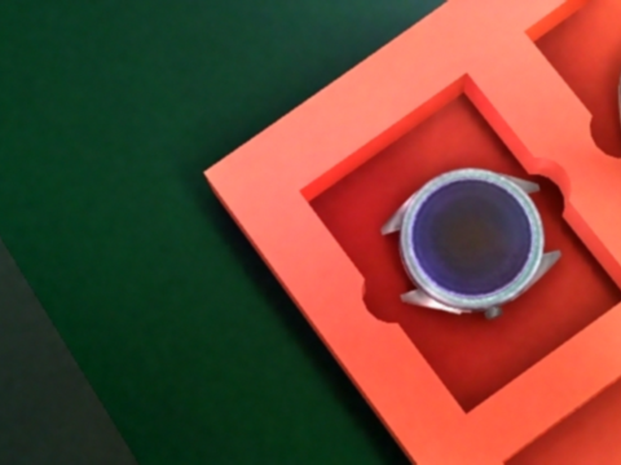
The distance from the camera to the surface at [22, 304] is 1.26 metres.
Measured point to point, the surface at [404, 296] and the surface at [484, 398] are 0.04 metres apart.
Along the camera's viewing axis, the surface at [404, 296] is 0.48 metres out.
From where the picture was taken, the surface at [533, 410] is about 0.46 metres away.
Straight-line distance, the surface at [593, 380] to the surface at [456, 348]: 0.04 metres.
The distance from the camera to the surface at [611, 357] comes out to 0.46 metres.
The range from the camera to the surface at [484, 398] is 0.48 metres.
